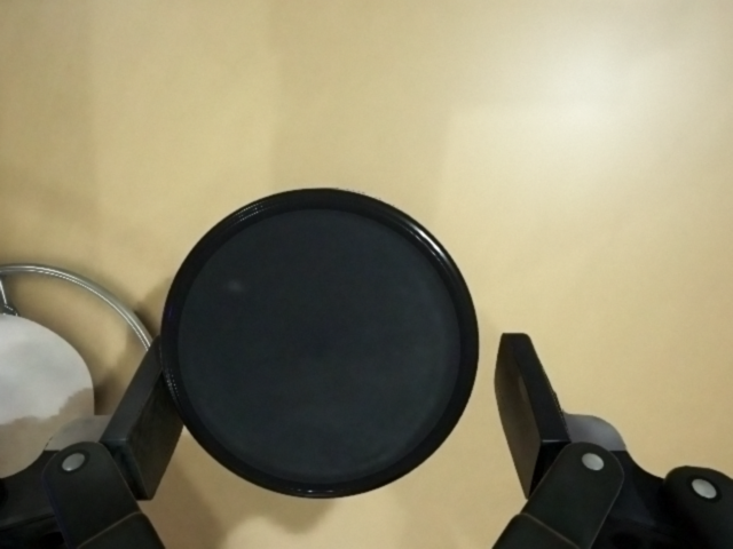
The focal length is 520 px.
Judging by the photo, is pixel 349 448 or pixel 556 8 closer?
pixel 349 448

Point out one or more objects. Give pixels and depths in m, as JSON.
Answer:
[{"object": "paper towel holder", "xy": [6, 310], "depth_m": 0.242}]

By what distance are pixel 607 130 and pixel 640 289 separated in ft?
0.247

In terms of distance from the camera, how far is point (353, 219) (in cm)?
11.6

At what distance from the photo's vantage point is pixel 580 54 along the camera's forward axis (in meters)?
0.232

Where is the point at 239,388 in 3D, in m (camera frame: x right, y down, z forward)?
(-0.029, 0.026, 0.121)

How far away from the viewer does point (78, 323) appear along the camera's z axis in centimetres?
24.7

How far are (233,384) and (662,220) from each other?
0.213 metres

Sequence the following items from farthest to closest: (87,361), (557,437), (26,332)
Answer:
(87,361)
(26,332)
(557,437)

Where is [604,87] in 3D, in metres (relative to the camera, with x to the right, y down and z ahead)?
(0.106, -0.084, 0.234)

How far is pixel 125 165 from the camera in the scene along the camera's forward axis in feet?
0.779

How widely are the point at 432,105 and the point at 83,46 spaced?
0.512 ft

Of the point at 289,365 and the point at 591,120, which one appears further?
the point at 591,120

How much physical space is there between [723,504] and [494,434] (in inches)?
6.53

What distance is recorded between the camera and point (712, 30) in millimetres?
231

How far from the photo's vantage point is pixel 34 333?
228mm

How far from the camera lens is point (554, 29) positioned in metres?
0.231

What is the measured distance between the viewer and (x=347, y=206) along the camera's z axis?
11.5 centimetres
